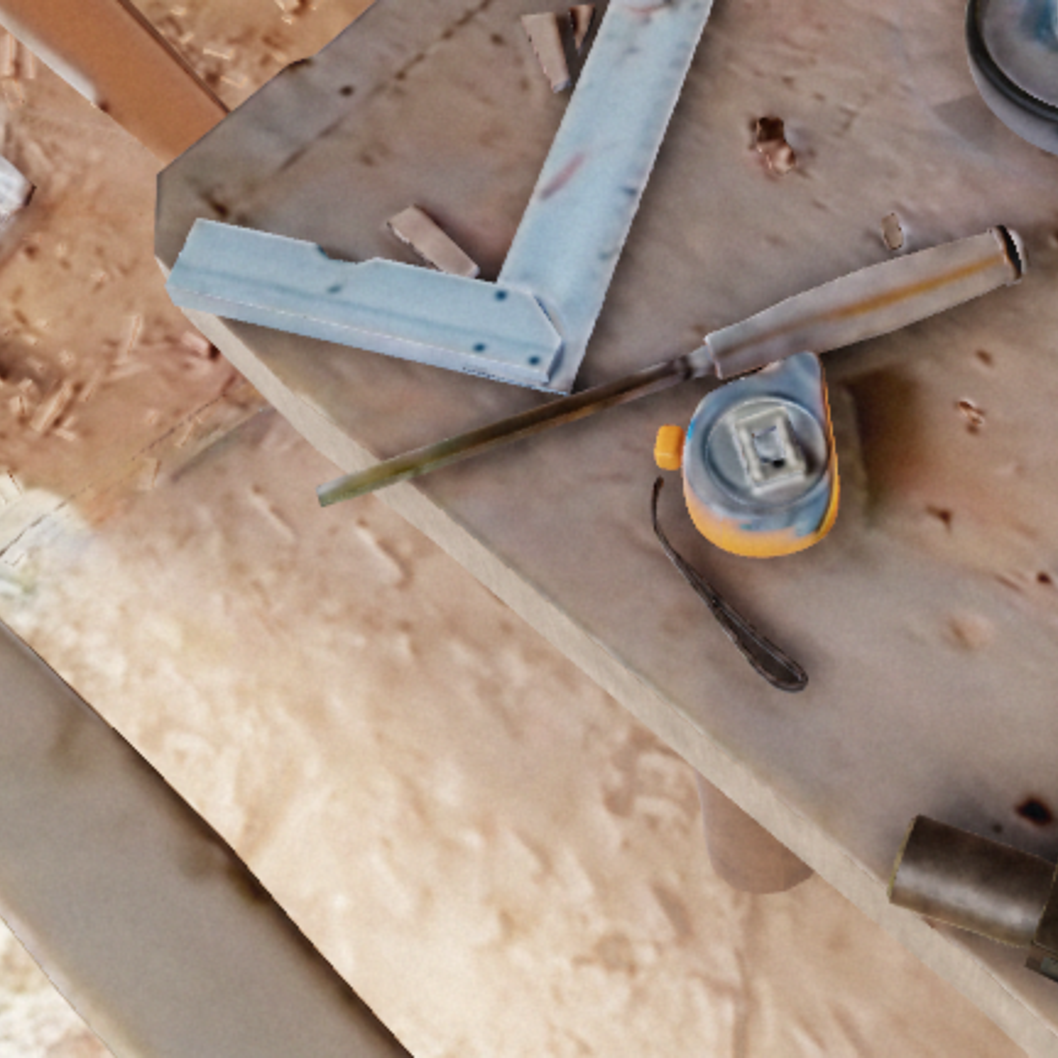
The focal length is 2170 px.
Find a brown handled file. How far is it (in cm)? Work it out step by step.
Location: (833, 314)
Edges: (316, 486), (1025, 250)
Apparent size = sqrt((1025 - 316)**2 + (486 - 250)**2) = 747 px
Physical size ~ 26.3 cm
Distance = focal length * physical size / apparent size = 2170 * 26.3 / 747 = 76.4 cm
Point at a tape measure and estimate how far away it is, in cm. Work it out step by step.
Location: (755, 493)
Edges: (726, 384), (801, 548)
Apparent size = sqrt((801 - 726)**2 + (548 - 384)**2) = 180 px
Physical size ~ 6.1 cm
Distance = focal length * physical size / apparent size = 2170 * 6.1 / 180 = 73.5 cm
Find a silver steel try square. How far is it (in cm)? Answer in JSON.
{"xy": [505, 317], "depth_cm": 77.6}
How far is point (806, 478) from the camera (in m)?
0.71
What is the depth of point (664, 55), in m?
0.83
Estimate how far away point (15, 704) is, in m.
0.62
